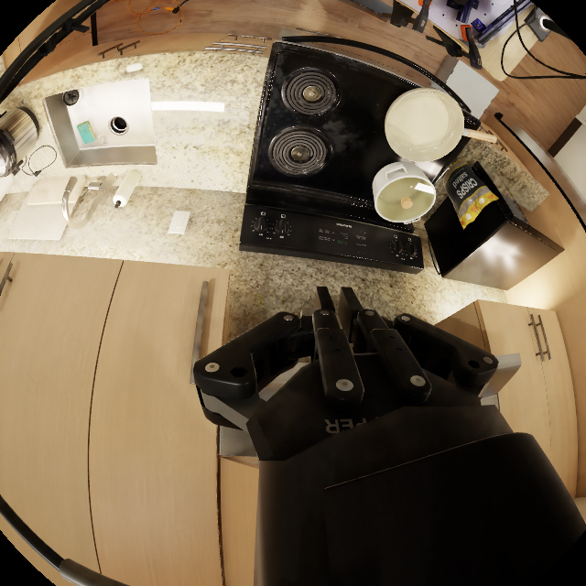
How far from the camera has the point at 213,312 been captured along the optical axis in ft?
1.648

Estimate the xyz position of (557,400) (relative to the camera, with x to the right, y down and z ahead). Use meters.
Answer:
(1.120, 0.456, 0.618)

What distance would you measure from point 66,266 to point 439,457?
0.713 meters

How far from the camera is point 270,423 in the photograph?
0.225 ft

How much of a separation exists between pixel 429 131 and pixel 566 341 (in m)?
1.233

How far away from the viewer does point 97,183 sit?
2.753ft

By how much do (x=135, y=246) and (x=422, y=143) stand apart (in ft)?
3.667

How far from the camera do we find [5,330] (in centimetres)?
33.8

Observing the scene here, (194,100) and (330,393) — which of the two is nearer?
(330,393)

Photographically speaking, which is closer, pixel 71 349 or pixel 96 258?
pixel 71 349

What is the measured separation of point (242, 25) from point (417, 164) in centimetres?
125.5

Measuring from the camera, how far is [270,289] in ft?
2.938

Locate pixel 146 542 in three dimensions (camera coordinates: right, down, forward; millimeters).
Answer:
(-269, 456, 260)

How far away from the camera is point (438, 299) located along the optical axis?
1.067 meters

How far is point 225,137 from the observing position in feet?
2.689

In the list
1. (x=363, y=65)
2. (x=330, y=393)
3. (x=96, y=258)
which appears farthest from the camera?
(x=363, y=65)

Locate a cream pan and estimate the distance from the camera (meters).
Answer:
[426, 130], 0.688 meters

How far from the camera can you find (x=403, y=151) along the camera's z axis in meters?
0.769
